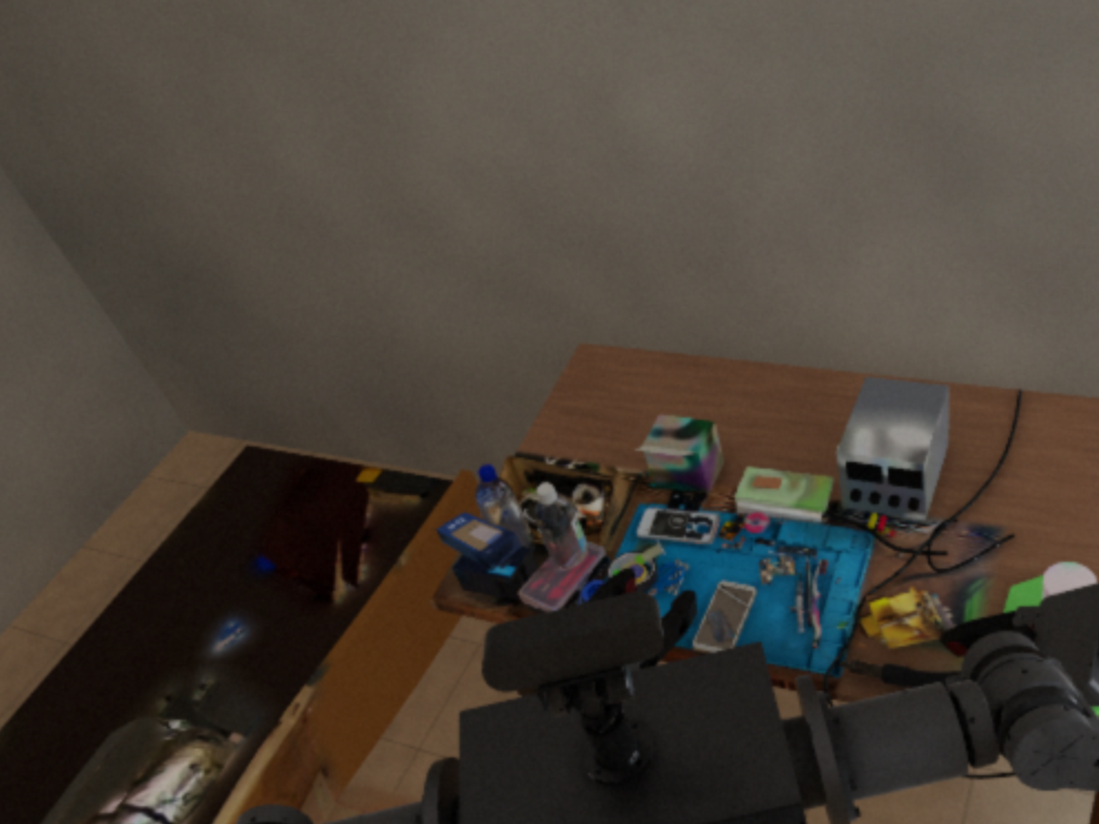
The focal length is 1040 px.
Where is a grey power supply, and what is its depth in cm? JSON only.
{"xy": [902, 414], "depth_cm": 187.4}
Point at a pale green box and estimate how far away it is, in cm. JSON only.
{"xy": [758, 485], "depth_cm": 197.4}
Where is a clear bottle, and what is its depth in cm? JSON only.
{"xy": [558, 523], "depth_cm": 183.3}
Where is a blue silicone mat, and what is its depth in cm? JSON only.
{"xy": [722, 565], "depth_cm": 190.7}
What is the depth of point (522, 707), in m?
1.054
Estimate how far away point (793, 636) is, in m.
1.769
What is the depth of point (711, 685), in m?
1.028
